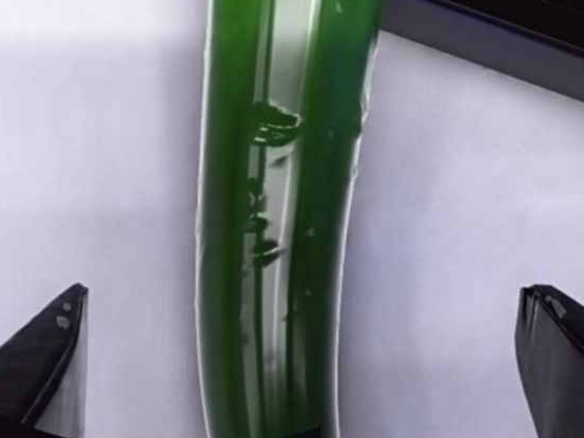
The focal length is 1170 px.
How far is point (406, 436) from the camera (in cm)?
21.5
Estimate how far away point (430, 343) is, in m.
0.221
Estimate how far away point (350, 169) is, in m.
0.199
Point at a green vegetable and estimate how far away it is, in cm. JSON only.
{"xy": [294, 193], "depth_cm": 19.3}
